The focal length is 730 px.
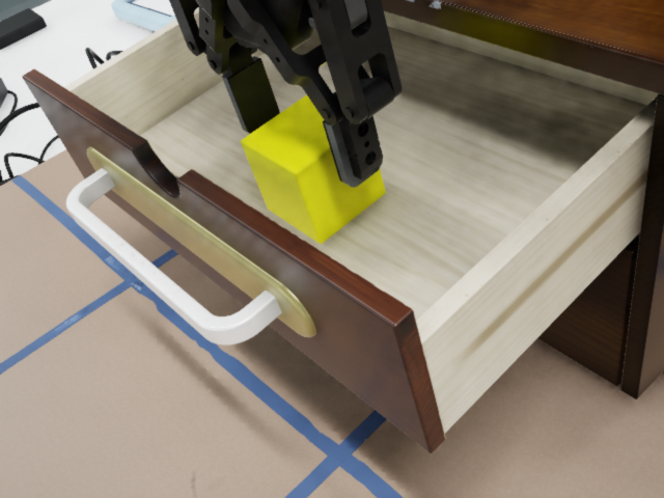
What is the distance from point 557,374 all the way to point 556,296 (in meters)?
0.138

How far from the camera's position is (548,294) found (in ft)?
1.023

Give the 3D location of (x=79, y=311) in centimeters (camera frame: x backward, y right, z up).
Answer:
(-56.0, -19.3, -4.8)

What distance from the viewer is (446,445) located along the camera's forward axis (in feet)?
1.366

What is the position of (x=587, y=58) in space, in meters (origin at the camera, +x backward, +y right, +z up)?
(-0.312, 0.109, 0.081)

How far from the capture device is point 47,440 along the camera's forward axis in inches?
18.59

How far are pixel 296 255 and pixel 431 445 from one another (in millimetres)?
96

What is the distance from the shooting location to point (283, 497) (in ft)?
1.348

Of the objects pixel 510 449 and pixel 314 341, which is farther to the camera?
pixel 510 449

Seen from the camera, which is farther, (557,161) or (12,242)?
(12,242)

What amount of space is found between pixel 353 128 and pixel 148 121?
23.4 centimetres

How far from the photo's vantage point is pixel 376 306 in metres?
0.250

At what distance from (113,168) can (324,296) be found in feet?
0.600

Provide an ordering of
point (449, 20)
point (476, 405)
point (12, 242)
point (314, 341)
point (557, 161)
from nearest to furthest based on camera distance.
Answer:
point (314, 341) → point (449, 20) → point (557, 161) → point (476, 405) → point (12, 242)

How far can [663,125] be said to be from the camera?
11.84 inches

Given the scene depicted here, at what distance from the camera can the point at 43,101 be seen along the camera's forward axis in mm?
445

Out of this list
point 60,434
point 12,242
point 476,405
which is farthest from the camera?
point 12,242

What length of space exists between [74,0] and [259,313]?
1193 mm

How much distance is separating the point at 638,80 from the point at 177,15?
224 millimetres

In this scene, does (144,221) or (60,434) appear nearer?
(144,221)

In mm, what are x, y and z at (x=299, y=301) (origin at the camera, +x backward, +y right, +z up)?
(-304, -14, -22)

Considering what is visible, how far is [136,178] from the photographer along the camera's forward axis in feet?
1.272

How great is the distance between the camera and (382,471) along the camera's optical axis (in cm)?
41.2
